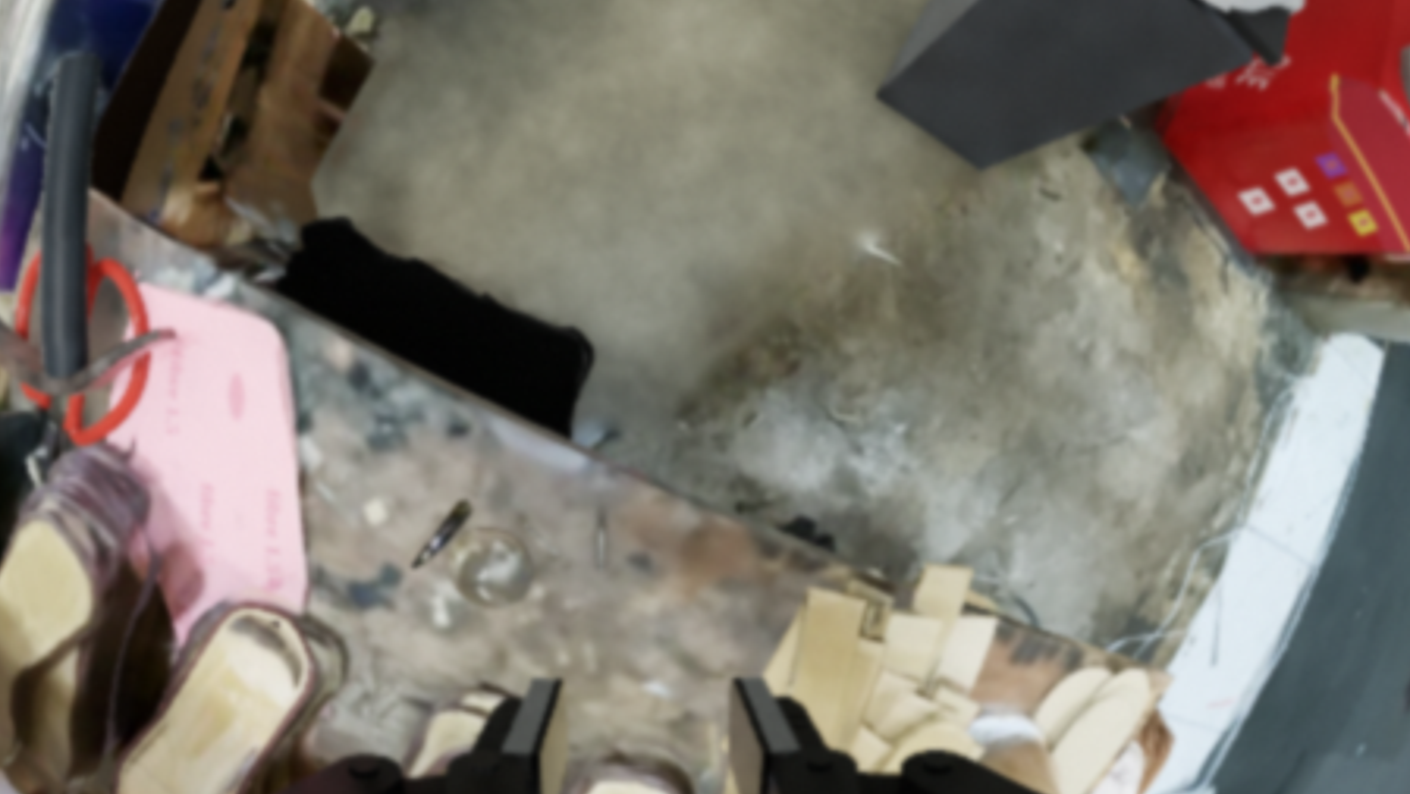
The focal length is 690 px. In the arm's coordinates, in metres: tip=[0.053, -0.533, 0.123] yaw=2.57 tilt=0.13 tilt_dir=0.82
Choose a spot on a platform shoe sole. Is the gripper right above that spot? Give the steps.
Platform shoe sole: at (224, 701)
Where the gripper would land: (652, 519)
Offset right in the image ≈ -0.186 m
Offset up in the image ≈ -0.085 m
Image right, in the arm's axes = (cos(yaw), sin(yaw)) = (cos(2.57), sin(2.57)) = (-0.841, 0.541)
Image up, in the arm's axes = (-sin(yaw), cos(yaw)) = (-0.541, -0.841)
Move = offset right * image right + offset up * image up = -0.186 * (-0.841, 0.541) + (-0.085) * (-0.541, -0.841) = (0.202, -0.029) m
Goal = tip + move = (0.053, -0.533) + (0.202, -0.029) = (0.255, -0.562) m
Distance to move = sqrt(0.202^2 + (-0.029)^2) = 0.204 m
Lined up (within 0.02 m)? 0.204 >= 0.02, so no
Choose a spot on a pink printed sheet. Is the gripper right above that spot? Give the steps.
Pink printed sheet: at (252, 525)
Where the gripper would land: (652, 519)
Offset right in the image ≈ -0.186 m
Offset up in the image ≈ -0.014 m
Image right, in the arm's axes = (cos(yaw), sin(yaw)) = (cos(2.57), sin(2.57)) = (-0.841, 0.541)
Image up, in the arm's axes = (-sin(yaw), cos(yaw)) = (-0.541, -0.841)
Move = offset right * image right + offset up * image up = -0.186 * (-0.841, 0.541) + (-0.014) * (-0.541, -0.841) = (0.164, -0.089) m
Goal = tip + move = (0.053, -0.533) + (0.164, -0.089) = (0.217, -0.622) m
Distance to move = sqrt(0.164^2 + (-0.089)^2) = 0.187 m
Lined up (within 0.02 m)? 0.187 >= 0.02, so no
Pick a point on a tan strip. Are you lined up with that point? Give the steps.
Tan strip: at (821, 666)
Where the gripper would land: (652, 519)
Offset right in the image ≈ 0.066 m
Offset up in the image ≈ -0.049 m
Image right, in the arm's axes = (cos(yaw), sin(yaw)) = (cos(2.57), sin(2.57)) = (-0.841, 0.541)
Image up, in the arm's axes = (-sin(yaw), cos(yaw)) = (-0.541, -0.841)
Move = offset right * image right + offset up * image up = 0.066 * (-0.841, 0.541) + (-0.049) * (-0.541, -0.841) = (-0.029, 0.077) m
Goal = tip + move = (0.053, -0.533) + (-0.029, 0.077) = (0.024, -0.456) m
Distance to move = sqrt((-0.029)^2 + 0.077^2) = 0.082 m
Lined up (within 0.02 m)? 0.082 >= 0.02, so no
